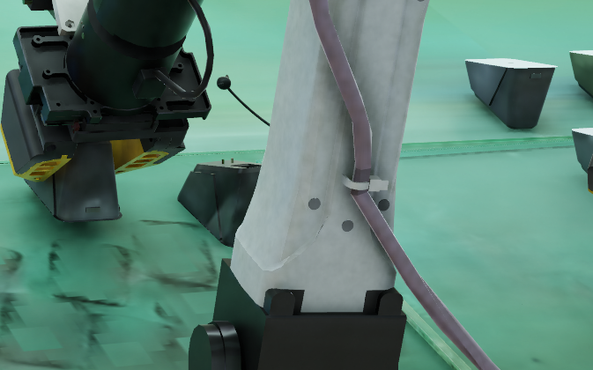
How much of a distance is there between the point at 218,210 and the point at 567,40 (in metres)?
0.537

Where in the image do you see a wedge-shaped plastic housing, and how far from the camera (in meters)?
(523,107), 1.622 meters

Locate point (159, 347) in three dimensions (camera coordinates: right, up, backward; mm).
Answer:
(-74, -88, -1243)

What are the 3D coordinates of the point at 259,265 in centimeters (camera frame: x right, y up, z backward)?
(-1.6, -3.5, -98.2)

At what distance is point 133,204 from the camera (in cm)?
138.6

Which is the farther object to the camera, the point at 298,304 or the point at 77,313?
the point at 77,313

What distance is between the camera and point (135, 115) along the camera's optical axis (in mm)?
1279

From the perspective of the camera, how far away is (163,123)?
1298 mm

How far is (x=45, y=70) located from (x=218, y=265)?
162 mm

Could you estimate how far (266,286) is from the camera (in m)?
0.978

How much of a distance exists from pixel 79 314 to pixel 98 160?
10.8 centimetres

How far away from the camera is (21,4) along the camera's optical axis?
1.675 meters

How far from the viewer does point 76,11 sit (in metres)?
1.294

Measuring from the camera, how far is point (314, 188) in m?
0.964

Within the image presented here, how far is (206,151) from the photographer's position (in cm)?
147.0

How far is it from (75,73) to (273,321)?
33.2 centimetres

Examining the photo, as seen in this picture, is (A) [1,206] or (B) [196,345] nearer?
(B) [196,345]
